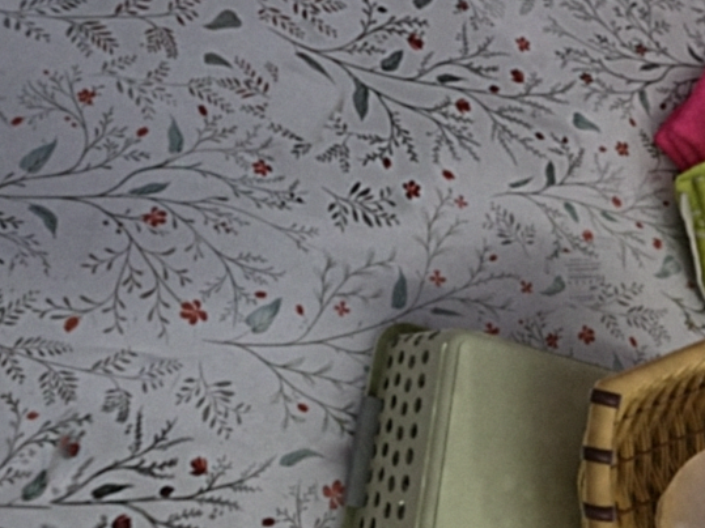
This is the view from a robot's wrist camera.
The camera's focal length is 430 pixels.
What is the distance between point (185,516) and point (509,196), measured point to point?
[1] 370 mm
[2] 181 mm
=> [1]
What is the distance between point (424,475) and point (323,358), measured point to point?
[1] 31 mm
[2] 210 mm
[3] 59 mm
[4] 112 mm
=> [4]
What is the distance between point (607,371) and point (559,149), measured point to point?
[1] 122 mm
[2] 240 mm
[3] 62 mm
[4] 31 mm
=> [2]
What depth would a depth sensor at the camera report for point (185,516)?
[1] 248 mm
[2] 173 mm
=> [1]
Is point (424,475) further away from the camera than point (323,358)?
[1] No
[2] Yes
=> [1]
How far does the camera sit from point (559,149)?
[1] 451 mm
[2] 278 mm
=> [1]
